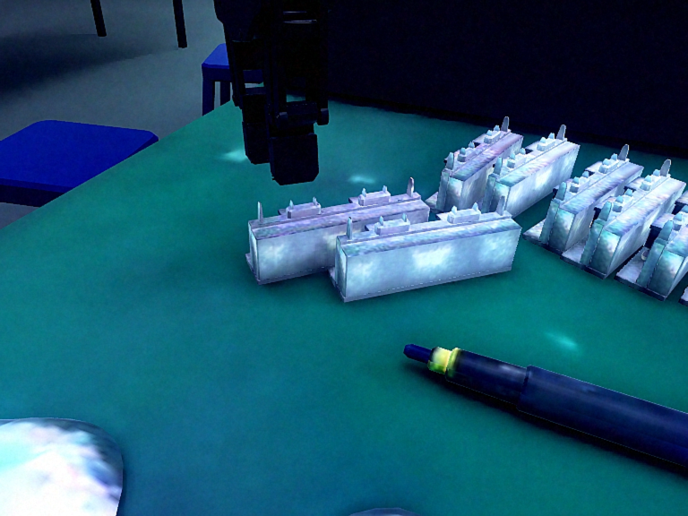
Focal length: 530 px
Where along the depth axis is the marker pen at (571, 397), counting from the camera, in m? roughly 0.176 m
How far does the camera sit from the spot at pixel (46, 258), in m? roughly 0.253 m
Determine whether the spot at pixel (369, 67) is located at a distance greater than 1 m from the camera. no
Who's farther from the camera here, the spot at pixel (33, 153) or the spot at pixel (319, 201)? the spot at pixel (33, 153)
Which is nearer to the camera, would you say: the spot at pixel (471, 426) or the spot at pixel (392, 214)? the spot at pixel (471, 426)
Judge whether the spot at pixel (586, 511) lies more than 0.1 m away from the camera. yes
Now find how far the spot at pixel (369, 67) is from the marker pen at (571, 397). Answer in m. roughly 0.332 m
